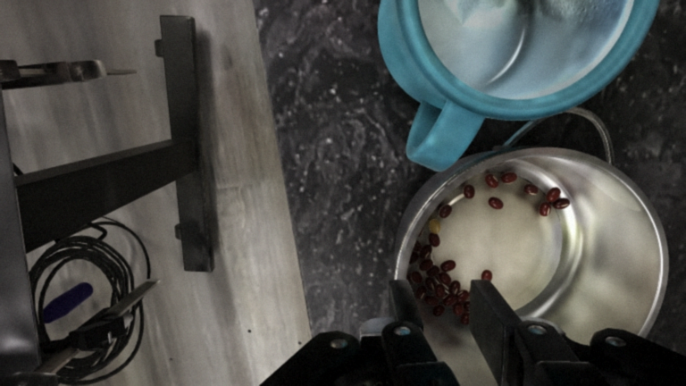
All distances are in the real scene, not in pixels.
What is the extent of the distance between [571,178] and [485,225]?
4.9cm

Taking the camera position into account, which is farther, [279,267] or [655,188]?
[279,267]

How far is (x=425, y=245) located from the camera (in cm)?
23.2

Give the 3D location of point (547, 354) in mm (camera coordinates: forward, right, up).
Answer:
(107, 52, -41)

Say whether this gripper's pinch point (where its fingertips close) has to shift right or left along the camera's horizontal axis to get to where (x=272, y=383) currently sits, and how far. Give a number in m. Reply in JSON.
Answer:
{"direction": "left", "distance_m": 0.054}

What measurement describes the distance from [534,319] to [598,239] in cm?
11.2

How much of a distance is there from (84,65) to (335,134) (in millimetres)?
309

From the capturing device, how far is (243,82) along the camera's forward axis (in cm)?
105.4

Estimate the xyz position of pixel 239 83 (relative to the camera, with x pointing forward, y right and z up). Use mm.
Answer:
(1055, -259, 275)

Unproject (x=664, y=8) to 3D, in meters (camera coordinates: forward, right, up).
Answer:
(0.210, 0.161, 0.092)

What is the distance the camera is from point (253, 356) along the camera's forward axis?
122.5cm

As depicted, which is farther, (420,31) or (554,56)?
(554,56)

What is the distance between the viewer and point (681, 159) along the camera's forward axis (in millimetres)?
227

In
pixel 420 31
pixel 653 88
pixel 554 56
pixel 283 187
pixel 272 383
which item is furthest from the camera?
pixel 283 187

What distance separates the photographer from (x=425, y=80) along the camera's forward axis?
0.142 metres

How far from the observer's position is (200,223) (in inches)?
41.08

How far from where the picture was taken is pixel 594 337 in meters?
0.115

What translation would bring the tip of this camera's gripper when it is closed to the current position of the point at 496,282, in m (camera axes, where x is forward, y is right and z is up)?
(0.072, 0.049, -0.008)

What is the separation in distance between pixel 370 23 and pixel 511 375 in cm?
16.9

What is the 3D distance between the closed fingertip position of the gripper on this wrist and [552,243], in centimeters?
10.6

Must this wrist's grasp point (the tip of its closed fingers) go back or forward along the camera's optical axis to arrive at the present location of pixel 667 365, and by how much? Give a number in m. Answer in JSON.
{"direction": "back", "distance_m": 0.064}

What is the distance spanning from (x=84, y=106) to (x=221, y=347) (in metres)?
0.749

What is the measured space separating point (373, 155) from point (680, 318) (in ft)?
0.677

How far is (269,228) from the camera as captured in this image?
1139 mm

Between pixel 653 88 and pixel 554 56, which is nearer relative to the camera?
pixel 554 56

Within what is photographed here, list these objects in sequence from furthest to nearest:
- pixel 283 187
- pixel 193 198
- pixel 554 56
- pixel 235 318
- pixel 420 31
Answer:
pixel 235 318
pixel 283 187
pixel 193 198
pixel 554 56
pixel 420 31

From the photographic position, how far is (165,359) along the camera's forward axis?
1.227 m
